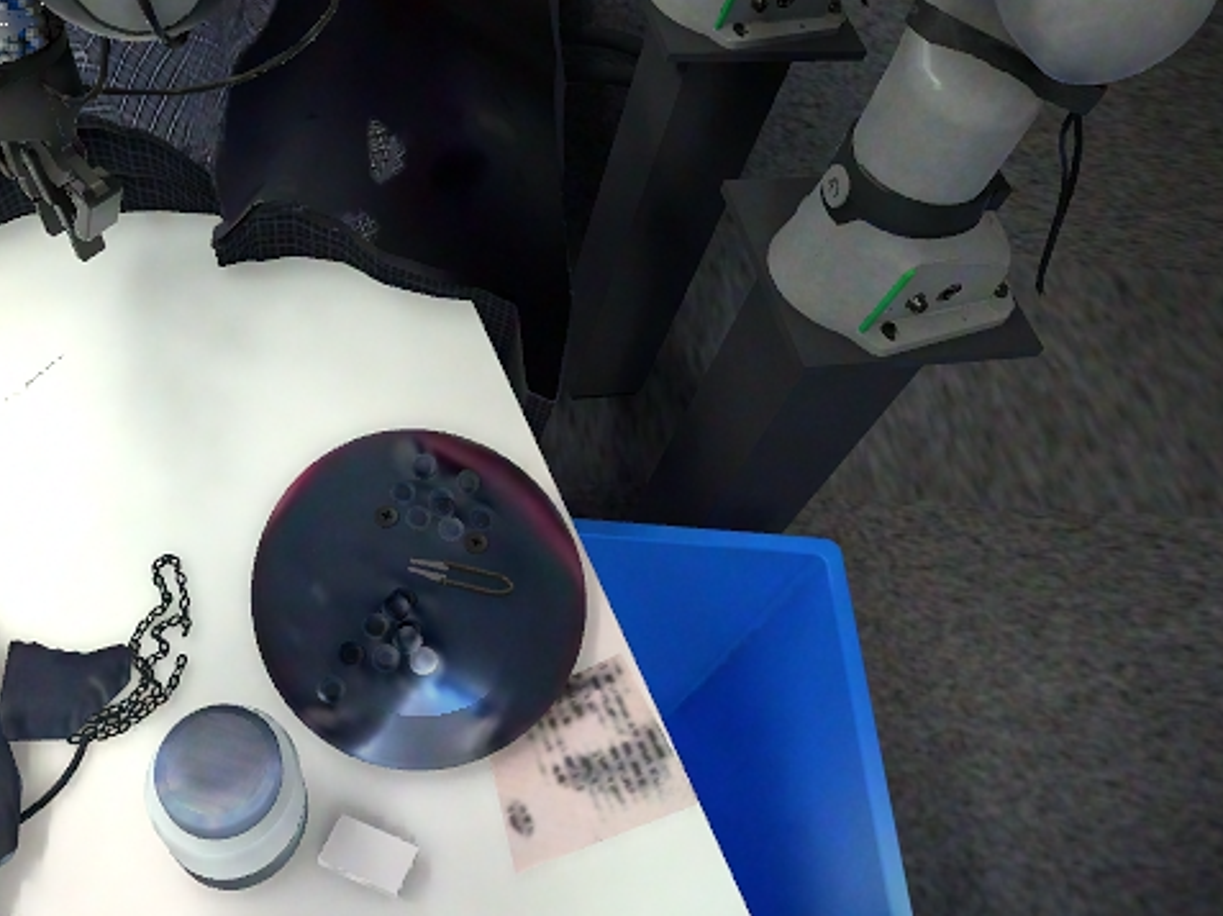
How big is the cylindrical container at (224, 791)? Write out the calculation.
Physical span ~ 6.6 cm
Endpoints: (217, 705), (217, 838)
Span in pixels = 838 - 705 = 133 px
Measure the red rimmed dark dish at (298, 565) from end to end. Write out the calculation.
Physical span ~ 23.5 cm
Endpoints: (251, 599), (587, 599)
Span in pixels = 587 - 251 = 336 px
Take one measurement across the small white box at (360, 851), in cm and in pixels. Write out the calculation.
Physical span ~ 5.2 cm
Endpoints: (328, 837), (407, 873)
Span in pixels = sqrt((407 - 328)**2 + (873 - 837)**2) = 87 px
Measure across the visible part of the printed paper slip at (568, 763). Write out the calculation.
Physical span ~ 12.0 cm
Endpoints: (497, 791), (659, 728)
Span in pixels = sqrt((659 - 497)**2 + (791 - 728)**2) = 174 px
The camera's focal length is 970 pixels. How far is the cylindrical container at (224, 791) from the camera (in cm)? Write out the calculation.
Depth = focal length * physical span / span in pixels = 970 * 6.6 / 133 = 48.1 cm
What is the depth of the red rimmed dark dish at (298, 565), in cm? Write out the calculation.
Depth = focal length * physical span / span in pixels = 970 * 23.5 / 336 = 67.8 cm
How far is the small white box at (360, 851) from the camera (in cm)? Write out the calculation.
Depth = focal length * physical span / span in pixels = 970 * 5.2 / 87 = 58.0 cm
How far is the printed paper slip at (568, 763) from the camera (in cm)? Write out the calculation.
Depth = focal length * physical span / span in pixels = 970 * 12.0 / 174 = 66.9 cm
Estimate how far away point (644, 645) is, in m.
1.192
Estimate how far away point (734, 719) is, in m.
1.170
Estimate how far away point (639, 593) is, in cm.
107.1
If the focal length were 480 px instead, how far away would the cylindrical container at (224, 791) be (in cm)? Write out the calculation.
Depth = focal length * physical span / span in pixels = 480 * 6.6 / 133 = 23.8 cm
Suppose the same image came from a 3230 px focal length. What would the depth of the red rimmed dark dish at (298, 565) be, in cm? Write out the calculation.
Depth = focal length * physical span / span in pixels = 3230 * 23.5 / 336 = 225.9 cm
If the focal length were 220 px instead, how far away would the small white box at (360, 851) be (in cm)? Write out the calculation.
Depth = focal length * physical span / span in pixels = 220 * 5.2 / 87 = 13.1 cm
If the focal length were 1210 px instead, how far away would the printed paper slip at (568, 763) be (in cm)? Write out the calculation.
Depth = focal length * physical span / span in pixels = 1210 * 12.0 / 174 = 83.4 cm
